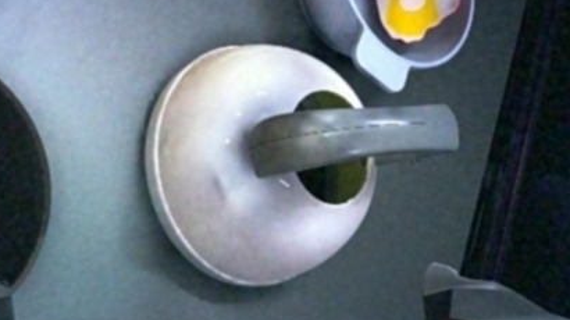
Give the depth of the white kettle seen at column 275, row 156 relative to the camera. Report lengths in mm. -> about 397 mm
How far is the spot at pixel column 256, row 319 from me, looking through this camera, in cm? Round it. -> about 48 cm
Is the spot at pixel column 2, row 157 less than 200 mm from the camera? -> no
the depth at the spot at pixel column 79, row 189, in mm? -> about 425 mm
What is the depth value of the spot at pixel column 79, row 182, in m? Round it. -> about 0.43 m
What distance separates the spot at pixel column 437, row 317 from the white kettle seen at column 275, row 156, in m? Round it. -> about 0.27 m
